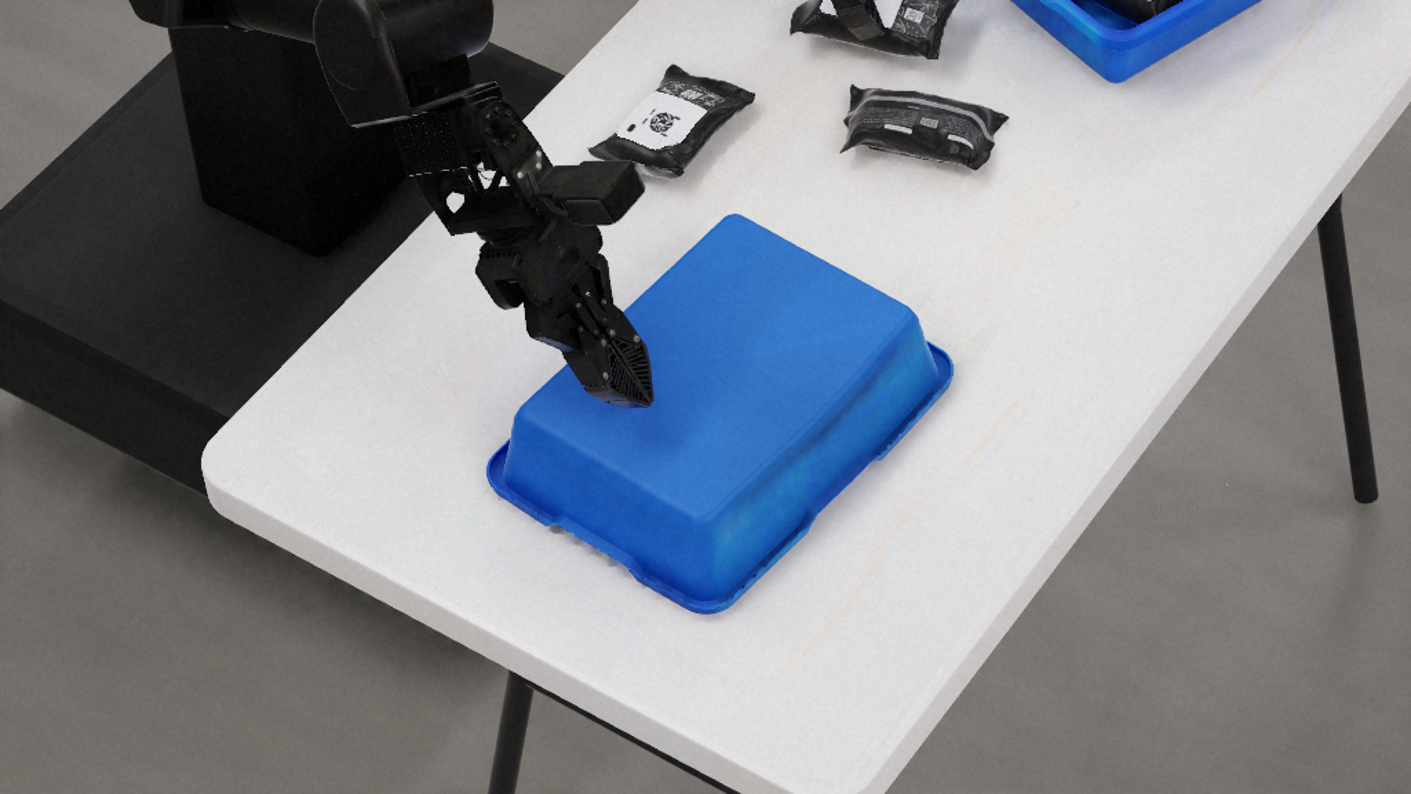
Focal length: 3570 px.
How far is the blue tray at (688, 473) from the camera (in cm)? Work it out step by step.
Real size ~ 30.0 cm
Edge pixels: (588, 544), (857, 278)
Size in pixels = sqrt((857 - 588)**2 + (544 - 278)**2) = 378 px
Depth = focal length * real size / size in pixels = 3570 * 30.0 / 378 = 283.3 cm
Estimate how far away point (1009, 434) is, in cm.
278.7
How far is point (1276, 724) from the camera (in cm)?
351.2
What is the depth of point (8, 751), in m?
3.564
